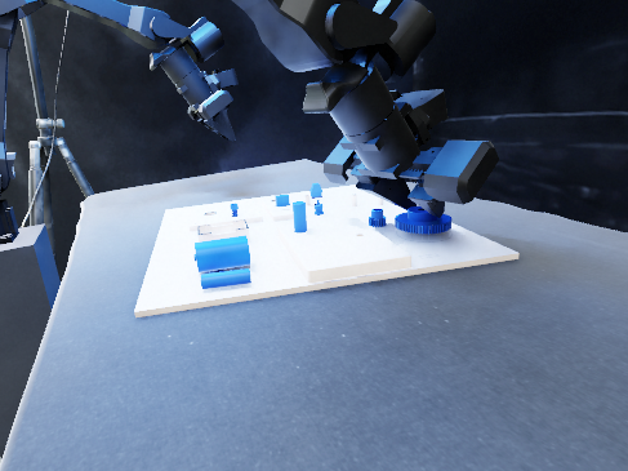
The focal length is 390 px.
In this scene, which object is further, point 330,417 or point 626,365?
point 626,365

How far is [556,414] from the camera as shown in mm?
246

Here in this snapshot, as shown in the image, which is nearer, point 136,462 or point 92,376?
point 136,462

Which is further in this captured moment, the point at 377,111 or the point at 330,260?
the point at 330,260

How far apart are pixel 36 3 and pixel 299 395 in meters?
0.733

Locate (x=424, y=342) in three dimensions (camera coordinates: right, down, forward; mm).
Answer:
(75, 76, 308)

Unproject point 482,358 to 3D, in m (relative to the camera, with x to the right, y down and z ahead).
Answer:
(0.107, 0.081, 0.292)

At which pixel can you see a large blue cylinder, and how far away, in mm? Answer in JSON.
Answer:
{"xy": [223, 248], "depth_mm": 410}

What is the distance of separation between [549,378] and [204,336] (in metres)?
0.235

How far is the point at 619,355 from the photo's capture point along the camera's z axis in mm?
295

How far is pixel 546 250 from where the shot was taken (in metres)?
0.460

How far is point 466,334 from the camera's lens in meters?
0.317

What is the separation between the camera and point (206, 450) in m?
0.213

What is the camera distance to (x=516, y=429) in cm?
23.6

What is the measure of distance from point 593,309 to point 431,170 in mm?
162

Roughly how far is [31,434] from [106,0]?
2.200 ft

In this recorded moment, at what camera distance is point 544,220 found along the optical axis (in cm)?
54.0

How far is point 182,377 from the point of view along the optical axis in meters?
0.268
